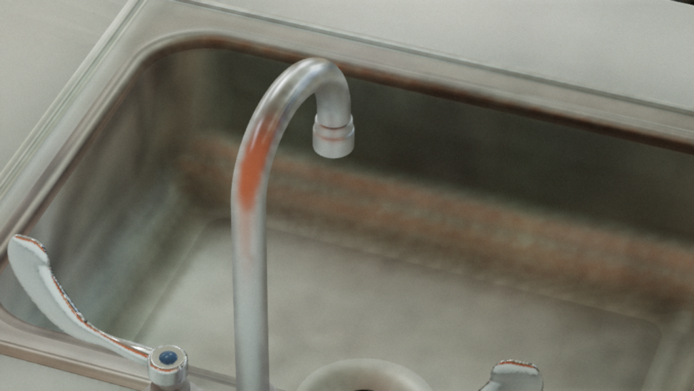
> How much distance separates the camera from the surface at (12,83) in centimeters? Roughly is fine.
169 centimetres.
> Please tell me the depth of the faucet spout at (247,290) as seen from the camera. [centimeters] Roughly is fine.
132 centimetres.
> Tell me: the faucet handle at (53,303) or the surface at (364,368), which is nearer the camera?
The faucet handle at (53,303).
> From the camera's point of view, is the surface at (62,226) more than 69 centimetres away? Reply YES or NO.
YES.
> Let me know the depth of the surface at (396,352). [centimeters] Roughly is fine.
166 centimetres.
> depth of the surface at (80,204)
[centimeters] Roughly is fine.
166 centimetres.
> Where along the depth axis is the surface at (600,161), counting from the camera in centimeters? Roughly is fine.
168 centimetres.
